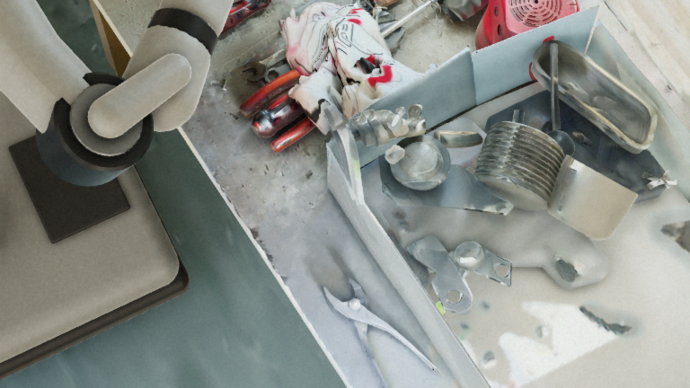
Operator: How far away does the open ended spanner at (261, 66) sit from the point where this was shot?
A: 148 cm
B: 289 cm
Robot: A
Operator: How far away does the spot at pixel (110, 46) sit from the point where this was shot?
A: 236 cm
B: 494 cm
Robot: A
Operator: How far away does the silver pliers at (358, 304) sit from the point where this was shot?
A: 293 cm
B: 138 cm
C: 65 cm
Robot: B
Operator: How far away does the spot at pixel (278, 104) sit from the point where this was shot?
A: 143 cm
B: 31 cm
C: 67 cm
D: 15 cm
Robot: A
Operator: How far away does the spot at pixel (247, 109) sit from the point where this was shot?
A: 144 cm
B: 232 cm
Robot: A
